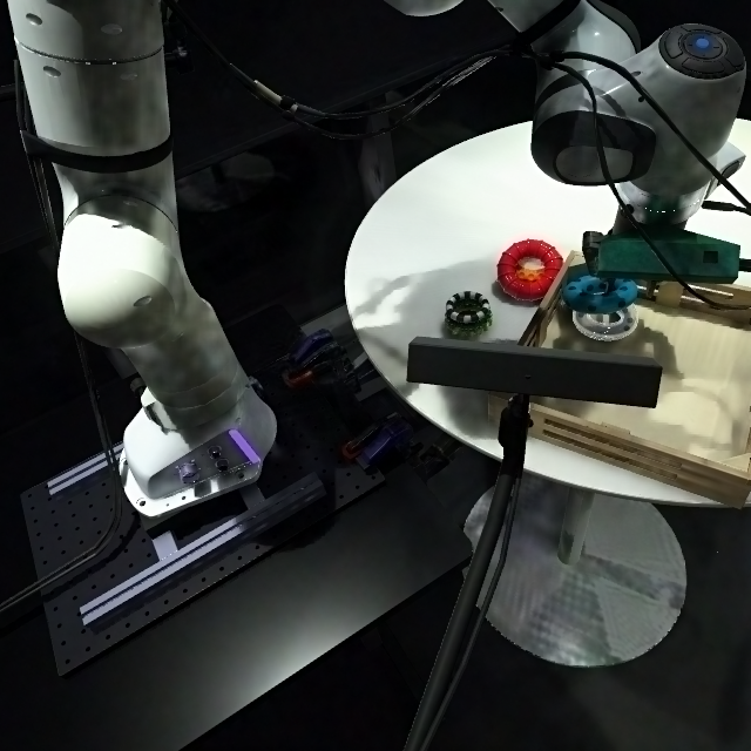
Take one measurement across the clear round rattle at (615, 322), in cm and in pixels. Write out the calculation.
Actual size ~ 7.8 cm
Edges: (577, 327), (638, 320)
Size in the image = sqrt((638 - 577)**2 + (327 - 320)**2) = 61 px
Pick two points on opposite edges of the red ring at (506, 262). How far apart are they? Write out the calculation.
Actual size ~ 9.1 cm
Edges: (511, 295), (543, 241)
Size in the image = sqrt((543 - 511)**2 + (295 - 241)**2) = 63 px
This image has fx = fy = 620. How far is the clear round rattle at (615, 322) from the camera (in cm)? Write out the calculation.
Depth = focal length * actual size / size in the image = 620 * 7.8 / 61 = 79.3 cm
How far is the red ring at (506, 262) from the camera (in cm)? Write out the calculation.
Depth = focal length * actual size / size in the image = 620 * 9.1 / 63 = 89.6 cm
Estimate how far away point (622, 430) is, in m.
0.671
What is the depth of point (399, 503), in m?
0.834
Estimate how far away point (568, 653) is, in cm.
155.6
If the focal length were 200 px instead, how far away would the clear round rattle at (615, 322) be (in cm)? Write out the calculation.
Depth = focal length * actual size / size in the image = 200 * 7.8 / 61 = 25.6 cm
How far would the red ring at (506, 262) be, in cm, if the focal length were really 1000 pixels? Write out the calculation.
Depth = focal length * actual size / size in the image = 1000 * 9.1 / 63 = 144.4 cm
